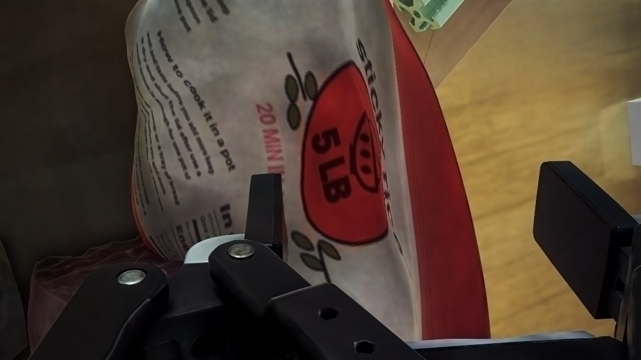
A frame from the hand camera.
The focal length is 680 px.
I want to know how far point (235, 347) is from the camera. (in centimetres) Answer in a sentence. Relative to the camera, point (235, 347) sits at a depth of 12.0 centimetres.
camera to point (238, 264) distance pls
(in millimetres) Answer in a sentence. The camera sees point (238, 264) at a depth of 115 millimetres.
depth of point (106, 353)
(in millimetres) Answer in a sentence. The camera is separated from point (106, 353) by 95 millimetres.
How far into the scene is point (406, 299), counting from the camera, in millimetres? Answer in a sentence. Measured from the camera, point (406, 299) is 250 millimetres away.
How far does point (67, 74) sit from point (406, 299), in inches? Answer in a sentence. As the crow flies, point (406, 299) to point (67, 74) is 9.0 inches.
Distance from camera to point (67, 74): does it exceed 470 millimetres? nope
